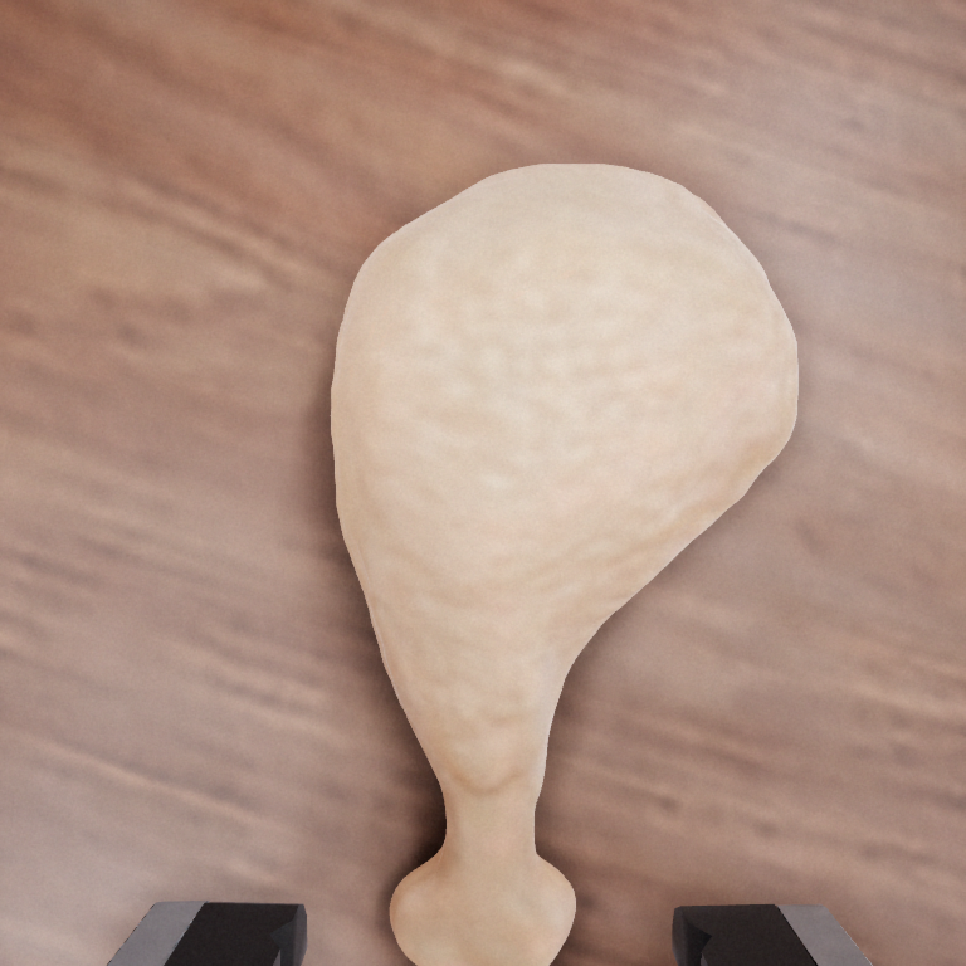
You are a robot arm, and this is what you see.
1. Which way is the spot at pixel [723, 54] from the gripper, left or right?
right
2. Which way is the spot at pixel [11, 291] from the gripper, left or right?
left
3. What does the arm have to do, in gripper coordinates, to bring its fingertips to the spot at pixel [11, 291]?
0.066 m left, then 0.077 m up, then 0.028 m forward
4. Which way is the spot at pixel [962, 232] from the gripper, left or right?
right
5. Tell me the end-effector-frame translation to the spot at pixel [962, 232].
0.068 m right, then 0.086 m up, then 0.031 m forward
